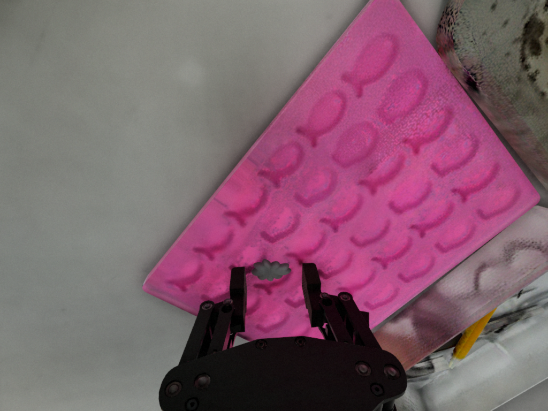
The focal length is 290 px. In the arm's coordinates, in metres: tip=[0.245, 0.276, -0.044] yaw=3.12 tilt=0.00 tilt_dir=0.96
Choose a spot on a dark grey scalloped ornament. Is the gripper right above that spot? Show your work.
Dark grey scalloped ornament: at (268, 267)
Spot straight below the gripper: (273, 273)
Gap right in the picture ≈ -0.003 m
Gap up in the picture ≈ 0.005 m
Picture right, in the arm's axes = (cos(yaw), sin(yaw)) = (cos(3.12), sin(3.12)) = (-1.000, 0.022)
Picture up, in the arm's axes = (-sin(yaw), cos(yaw)) = (-0.022, -1.000)
Move = gap right · picture right + gap up · picture up = -0.003 · (-1.000, 0.022) + 0.005 · (-0.022, -1.000) = (0.003, -0.005) m
New position = tip + move = (0.245, 0.276) + (0.003, -0.005) = (0.248, 0.271) m
Distance to move = √(0.003² + (-0.005)²) = 0.006 m
Lined up (within 0.02 m)? 0.006 < 0.02, so yes
